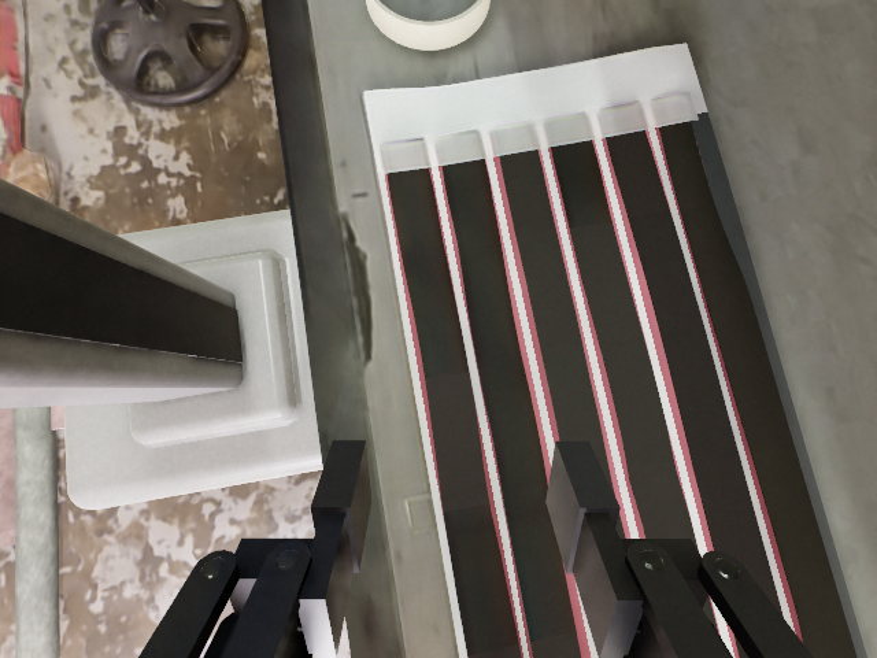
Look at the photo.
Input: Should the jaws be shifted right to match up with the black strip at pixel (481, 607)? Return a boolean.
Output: True
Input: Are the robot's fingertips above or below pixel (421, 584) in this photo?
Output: In the photo, the robot's fingertips are above pixel (421, 584).
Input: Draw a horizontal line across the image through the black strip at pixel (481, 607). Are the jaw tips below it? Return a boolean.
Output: False.
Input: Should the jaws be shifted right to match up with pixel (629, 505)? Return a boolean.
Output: True
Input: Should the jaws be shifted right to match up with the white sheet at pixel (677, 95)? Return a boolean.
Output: True
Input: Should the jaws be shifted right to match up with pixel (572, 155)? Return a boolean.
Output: True
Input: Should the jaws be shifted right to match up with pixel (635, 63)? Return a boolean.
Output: True
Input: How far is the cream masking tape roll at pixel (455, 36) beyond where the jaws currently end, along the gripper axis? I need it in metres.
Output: 0.257 metres in the pointing direction.
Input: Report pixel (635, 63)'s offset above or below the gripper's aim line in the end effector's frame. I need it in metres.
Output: You'd move 0.104 metres up.
